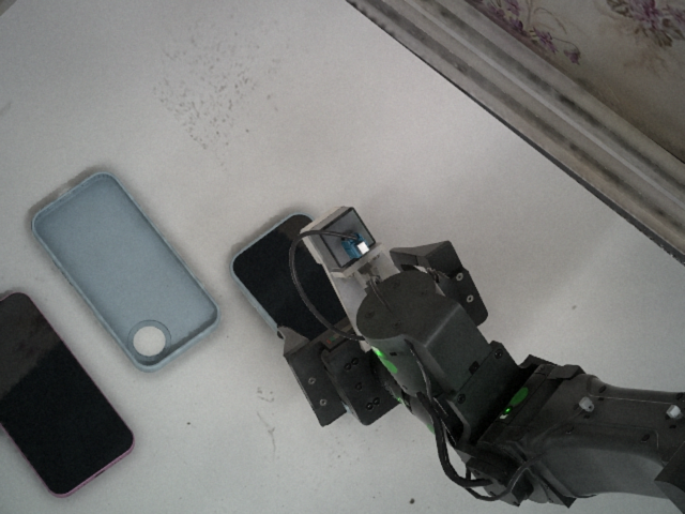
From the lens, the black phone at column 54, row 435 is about 1.85 metres away.
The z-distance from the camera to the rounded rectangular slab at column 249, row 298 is 1.88 metres.
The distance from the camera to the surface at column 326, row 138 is 1.94 metres.
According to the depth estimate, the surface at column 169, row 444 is 1.85 metres from the camera.
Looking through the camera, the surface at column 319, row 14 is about 1.98 metres away.
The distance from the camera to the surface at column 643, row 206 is 1.95 metres.
